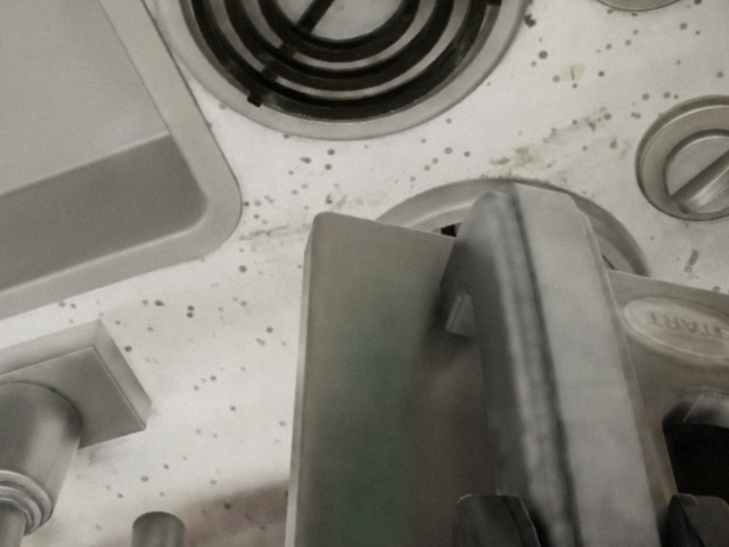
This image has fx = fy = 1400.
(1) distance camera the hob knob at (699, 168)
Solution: 0.529 m
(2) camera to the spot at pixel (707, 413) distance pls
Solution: 0.243 m
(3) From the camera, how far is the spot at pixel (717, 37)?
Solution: 0.509 m
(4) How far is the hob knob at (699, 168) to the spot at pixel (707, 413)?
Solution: 0.300 m
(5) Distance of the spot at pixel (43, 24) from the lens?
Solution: 0.578 m
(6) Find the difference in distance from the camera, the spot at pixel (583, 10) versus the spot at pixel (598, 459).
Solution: 0.337 m
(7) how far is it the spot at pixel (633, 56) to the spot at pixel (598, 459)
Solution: 0.369 m
